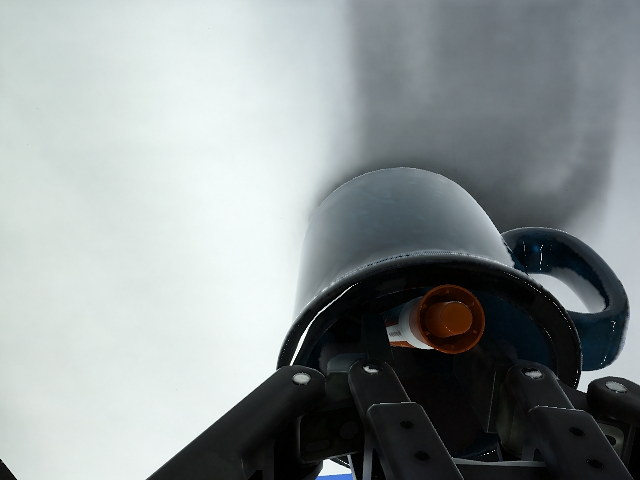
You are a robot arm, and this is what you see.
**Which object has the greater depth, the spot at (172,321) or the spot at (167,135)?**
The spot at (172,321).

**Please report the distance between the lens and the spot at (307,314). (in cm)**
14.3 cm.

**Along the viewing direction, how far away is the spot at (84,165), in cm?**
21.8 cm.

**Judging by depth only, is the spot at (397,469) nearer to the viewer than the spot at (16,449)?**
Yes.

